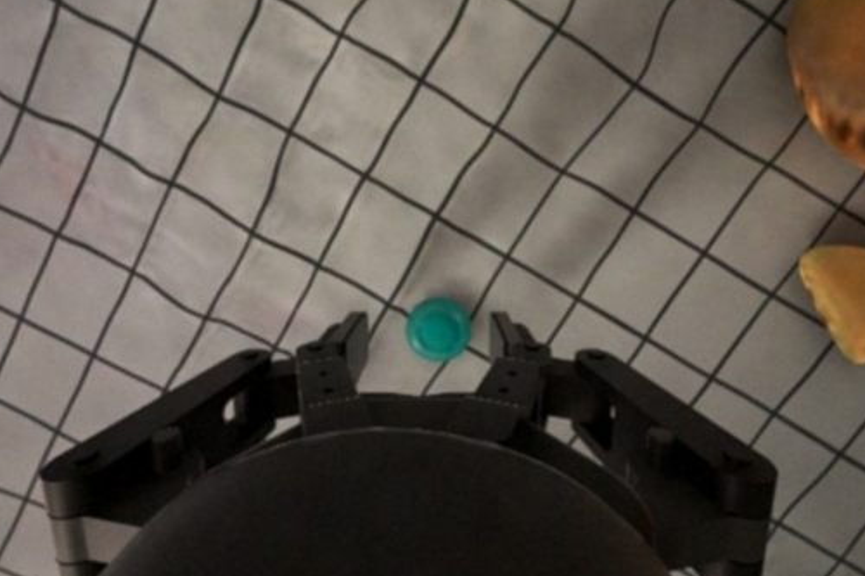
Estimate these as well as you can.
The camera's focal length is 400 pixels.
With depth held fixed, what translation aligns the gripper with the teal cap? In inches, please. 0.2 in to the right, 0.2 in up
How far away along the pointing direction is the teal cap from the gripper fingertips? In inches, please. 0.5 in
